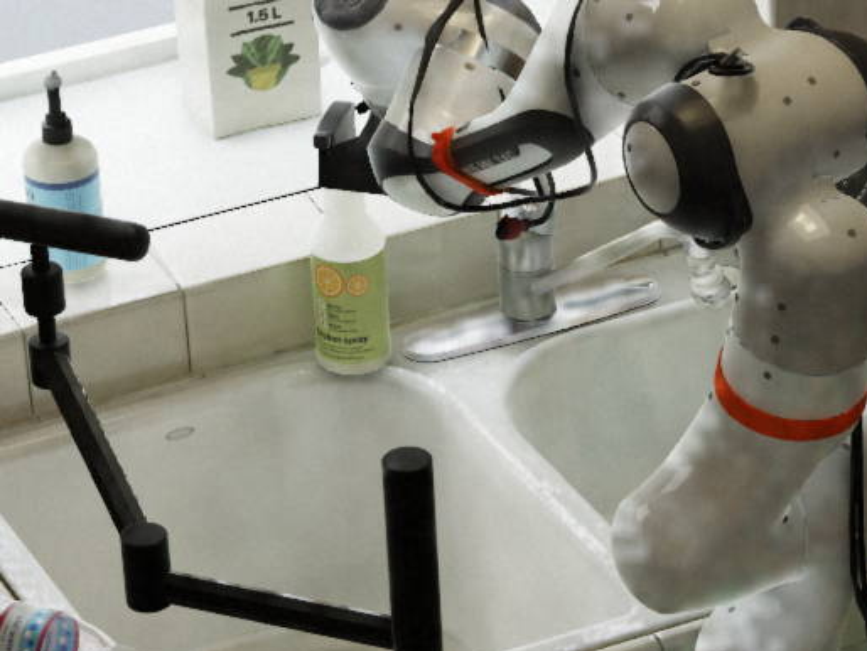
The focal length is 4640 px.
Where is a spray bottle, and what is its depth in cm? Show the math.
Pixel: (351, 294)
Edges: (312, 282), (386, 278)
Span in pixels = √((386 - 312)² + (282 - 278)²) = 74 px
Real span ≈ 6.5 cm
Distance from the camera = focal length · real span / span in pixels = 4640 · 6.5 / 74 = 407.6 cm
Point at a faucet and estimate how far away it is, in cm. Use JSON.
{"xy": [518, 260], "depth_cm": 411.7}
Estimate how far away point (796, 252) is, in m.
3.303
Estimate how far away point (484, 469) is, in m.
3.998
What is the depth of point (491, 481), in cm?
399.0
